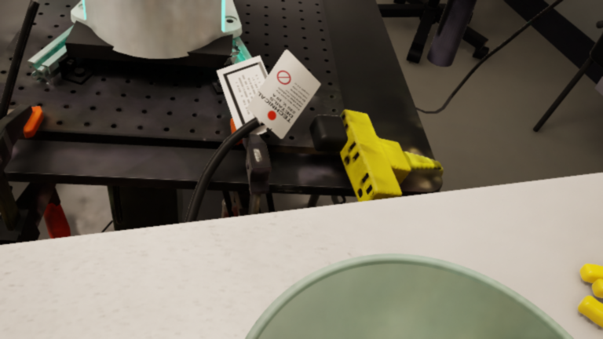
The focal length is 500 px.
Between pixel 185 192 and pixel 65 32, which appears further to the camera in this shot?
pixel 185 192

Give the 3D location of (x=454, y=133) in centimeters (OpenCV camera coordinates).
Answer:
(59.3, -14.2, 192.6)

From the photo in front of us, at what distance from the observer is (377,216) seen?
377 mm

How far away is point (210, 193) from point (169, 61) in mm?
865

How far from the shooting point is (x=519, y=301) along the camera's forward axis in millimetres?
233

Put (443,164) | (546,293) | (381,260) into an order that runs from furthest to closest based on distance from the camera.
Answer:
(443,164) > (546,293) > (381,260)

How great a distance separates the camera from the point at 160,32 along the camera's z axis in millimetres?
503

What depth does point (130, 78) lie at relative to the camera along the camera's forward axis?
546 mm

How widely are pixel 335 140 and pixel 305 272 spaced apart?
17.4cm

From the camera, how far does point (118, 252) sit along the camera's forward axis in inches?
12.78

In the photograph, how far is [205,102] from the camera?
21.09 inches

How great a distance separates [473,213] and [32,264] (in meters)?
0.316

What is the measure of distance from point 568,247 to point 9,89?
481 mm

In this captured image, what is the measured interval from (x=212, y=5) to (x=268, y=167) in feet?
0.682

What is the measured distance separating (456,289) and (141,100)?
1.285 ft

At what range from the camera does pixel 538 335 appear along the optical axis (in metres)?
0.231

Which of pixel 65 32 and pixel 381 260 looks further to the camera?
pixel 65 32

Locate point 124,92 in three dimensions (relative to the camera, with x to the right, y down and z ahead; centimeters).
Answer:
(-18.8, -8.1, 52.7)

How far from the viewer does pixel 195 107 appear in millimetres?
526

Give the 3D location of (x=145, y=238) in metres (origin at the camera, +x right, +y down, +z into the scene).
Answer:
(-0.105, 0.046, 0.335)

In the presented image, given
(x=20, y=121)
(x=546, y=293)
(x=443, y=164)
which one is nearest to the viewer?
(x=546, y=293)

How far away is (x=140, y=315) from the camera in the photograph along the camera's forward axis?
0.971 feet

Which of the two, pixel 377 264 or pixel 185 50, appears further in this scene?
pixel 185 50
